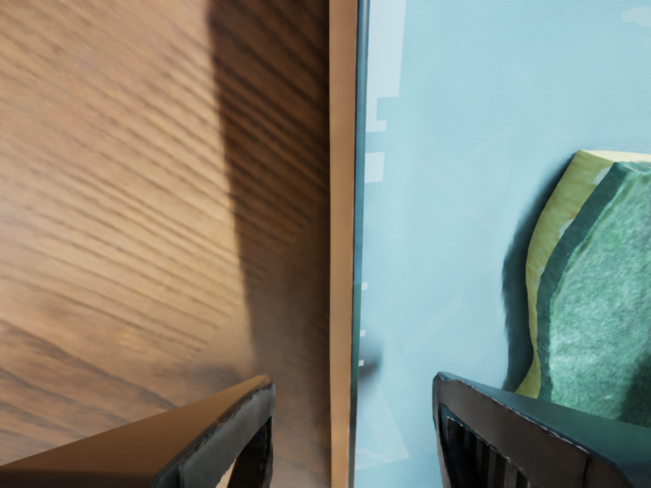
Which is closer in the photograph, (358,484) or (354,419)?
(354,419)

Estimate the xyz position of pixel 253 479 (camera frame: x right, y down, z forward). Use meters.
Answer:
(-0.016, 0.053, 0.100)

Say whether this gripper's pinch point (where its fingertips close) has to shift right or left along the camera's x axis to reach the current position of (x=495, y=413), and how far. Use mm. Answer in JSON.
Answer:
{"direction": "right", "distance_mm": 22}

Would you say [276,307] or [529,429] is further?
[276,307]

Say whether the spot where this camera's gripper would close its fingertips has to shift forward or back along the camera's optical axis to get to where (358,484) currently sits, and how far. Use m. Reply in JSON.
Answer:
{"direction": "forward", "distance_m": 0.056}

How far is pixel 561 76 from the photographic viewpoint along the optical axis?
106 mm

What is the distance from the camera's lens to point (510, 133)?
0.365 ft

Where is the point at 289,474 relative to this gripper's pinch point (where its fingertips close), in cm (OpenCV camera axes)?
(-2.2, 5.2, 5.9)

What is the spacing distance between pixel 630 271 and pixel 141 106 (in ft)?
0.429

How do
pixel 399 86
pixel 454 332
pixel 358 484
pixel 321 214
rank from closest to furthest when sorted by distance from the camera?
pixel 399 86
pixel 321 214
pixel 454 332
pixel 358 484

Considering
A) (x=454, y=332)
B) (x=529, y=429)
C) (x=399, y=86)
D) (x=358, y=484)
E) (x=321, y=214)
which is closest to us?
(x=529, y=429)

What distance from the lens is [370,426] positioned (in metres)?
0.160

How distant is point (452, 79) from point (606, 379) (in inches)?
4.52

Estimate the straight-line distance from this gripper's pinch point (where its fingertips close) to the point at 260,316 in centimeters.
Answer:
3.6

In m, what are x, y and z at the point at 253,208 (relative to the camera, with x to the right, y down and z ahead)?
(-0.019, -0.009, 0.117)

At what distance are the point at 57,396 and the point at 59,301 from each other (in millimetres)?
36

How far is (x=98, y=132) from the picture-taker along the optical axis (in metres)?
0.099

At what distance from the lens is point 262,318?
136 millimetres

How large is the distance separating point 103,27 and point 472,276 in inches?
4.41

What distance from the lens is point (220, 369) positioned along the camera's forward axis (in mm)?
143

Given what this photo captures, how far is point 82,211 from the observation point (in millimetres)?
107

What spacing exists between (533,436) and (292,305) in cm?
8.3

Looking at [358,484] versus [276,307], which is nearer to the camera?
[276,307]

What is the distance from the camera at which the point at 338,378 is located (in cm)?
11.9

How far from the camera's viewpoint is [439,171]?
11.2cm

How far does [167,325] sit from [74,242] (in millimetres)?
35

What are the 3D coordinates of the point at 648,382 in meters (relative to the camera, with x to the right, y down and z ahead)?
(0.110, 0.047, 0.153)
